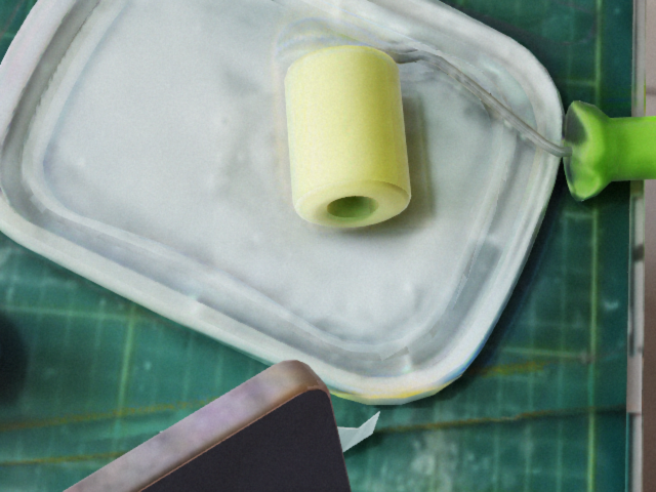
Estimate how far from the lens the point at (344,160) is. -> It's 0.53 metres away.
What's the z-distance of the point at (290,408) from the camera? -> 0.32 metres.
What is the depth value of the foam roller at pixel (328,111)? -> It's 0.54 metres away.
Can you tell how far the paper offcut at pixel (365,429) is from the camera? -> It's 0.53 metres away.
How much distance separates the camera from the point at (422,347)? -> 0.55 metres or so.
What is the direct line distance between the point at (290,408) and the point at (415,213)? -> Best guess: 0.26 metres.
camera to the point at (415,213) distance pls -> Its depth is about 0.57 metres.
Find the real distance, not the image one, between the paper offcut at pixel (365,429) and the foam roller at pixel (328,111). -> It comes to 0.10 metres.
